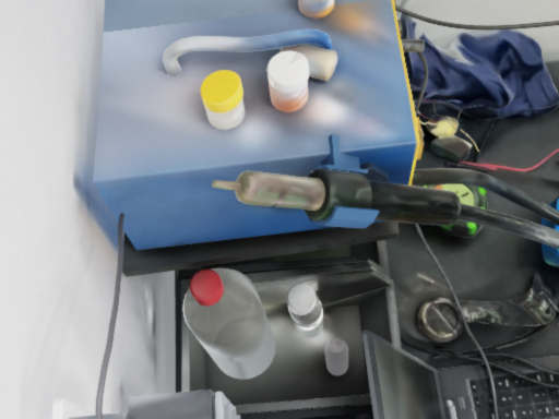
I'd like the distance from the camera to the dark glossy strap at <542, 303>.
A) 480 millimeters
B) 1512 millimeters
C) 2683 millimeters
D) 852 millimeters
D
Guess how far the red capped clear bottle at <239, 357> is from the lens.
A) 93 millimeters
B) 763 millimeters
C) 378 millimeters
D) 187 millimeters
B
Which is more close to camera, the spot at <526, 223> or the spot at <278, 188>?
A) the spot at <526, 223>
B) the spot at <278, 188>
B
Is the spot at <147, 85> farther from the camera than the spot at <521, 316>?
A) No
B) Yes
A
